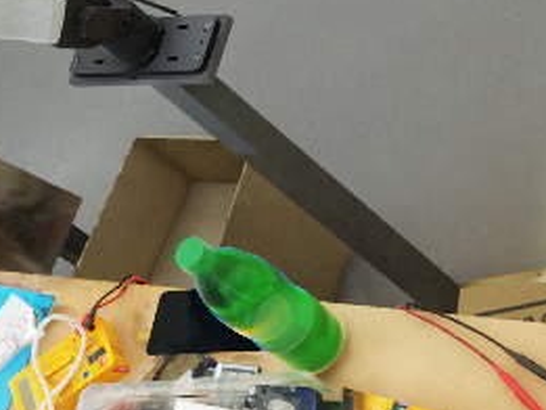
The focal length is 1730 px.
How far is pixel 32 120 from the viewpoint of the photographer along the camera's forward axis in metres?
3.213

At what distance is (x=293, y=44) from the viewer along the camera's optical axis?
115.04 inches

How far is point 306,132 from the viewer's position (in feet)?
9.242

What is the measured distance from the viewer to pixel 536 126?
256.7 centimetres

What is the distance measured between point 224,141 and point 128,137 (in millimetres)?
964

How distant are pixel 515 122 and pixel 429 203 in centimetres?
17.6

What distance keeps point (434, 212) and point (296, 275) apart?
0.770 ft

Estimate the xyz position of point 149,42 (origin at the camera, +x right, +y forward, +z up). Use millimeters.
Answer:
(-137, 1930, 180)

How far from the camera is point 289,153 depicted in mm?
2156

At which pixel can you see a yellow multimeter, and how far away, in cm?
(91, 371), 175.7 cm

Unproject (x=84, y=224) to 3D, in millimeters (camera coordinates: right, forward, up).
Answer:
(-328, 3011, -35)

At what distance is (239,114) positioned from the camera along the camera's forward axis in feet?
6.805

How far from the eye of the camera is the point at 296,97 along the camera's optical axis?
286.5 cm

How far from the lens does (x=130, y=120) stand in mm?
3064
